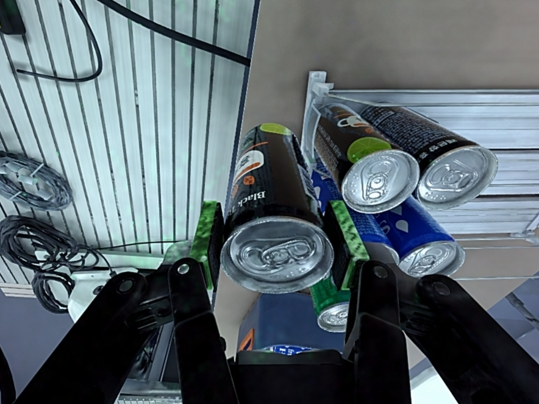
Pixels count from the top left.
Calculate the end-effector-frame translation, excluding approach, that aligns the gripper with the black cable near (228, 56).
5.0 cm left, 6.0 cm up
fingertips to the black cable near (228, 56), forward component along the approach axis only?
24.9 cm
